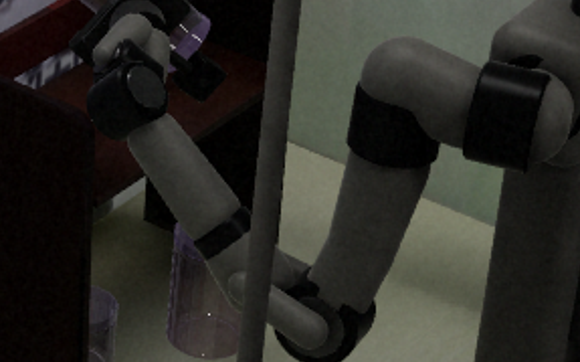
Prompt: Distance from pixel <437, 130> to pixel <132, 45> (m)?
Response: 0.35 metres

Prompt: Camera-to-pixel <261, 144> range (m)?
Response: 2.31 metres

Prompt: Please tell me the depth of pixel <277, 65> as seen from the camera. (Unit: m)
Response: 2.26 metres

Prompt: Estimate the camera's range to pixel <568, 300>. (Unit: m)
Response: 2.80 metres

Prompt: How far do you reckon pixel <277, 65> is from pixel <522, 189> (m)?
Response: 0.55 metres

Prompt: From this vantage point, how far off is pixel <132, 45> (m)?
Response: 2.80 metres

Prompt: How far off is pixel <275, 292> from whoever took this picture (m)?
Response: 2.73 metres

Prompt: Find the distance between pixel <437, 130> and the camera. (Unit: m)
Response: 2.62 metres

